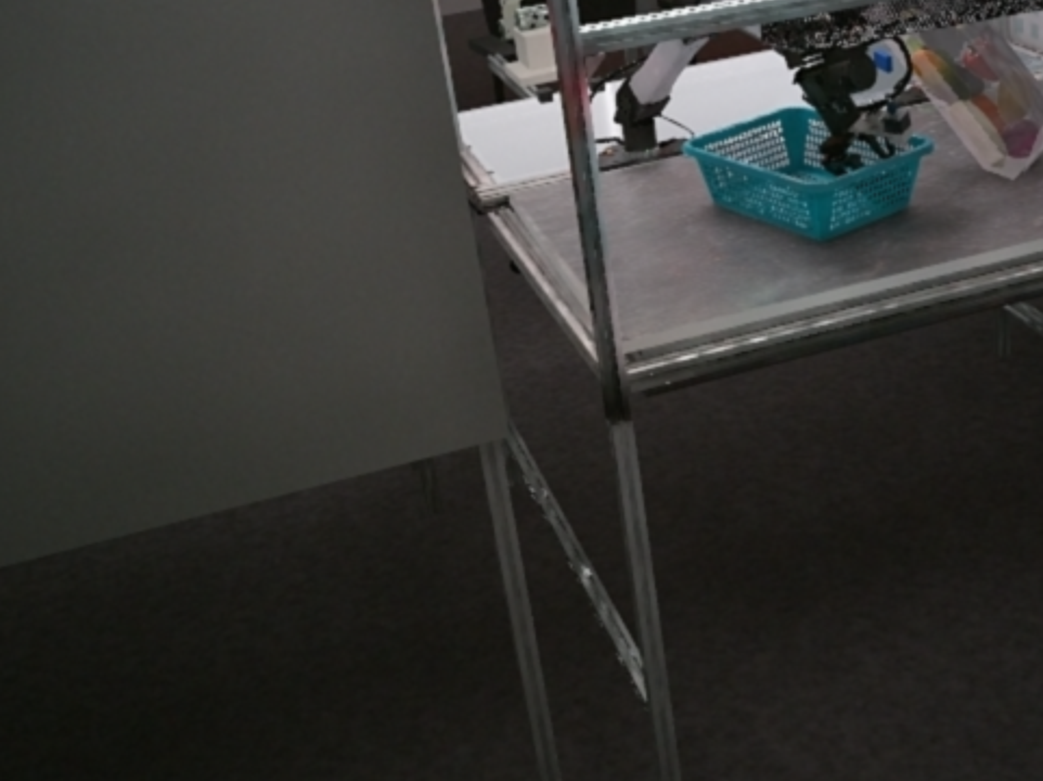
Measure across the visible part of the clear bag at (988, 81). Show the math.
Actual size ≈ 15.9 cm
Edges: (943, 117), (1019, 58)
Apparent size = sqrt((1019 - 943)^2 + (117 - 58)^2) = 96 px
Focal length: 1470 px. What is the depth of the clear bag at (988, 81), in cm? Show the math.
Distance = focal length * actual size / apparent size = 1470 * 15.9 / 96 = 243.5 cm
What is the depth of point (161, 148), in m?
1.658
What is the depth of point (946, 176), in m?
2.429
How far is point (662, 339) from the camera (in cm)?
201.4
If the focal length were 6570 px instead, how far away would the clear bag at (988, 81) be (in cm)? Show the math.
Distance = focal length * actual size / apparent size = 6570 * 15.9 / 96 = 1088.2 cm
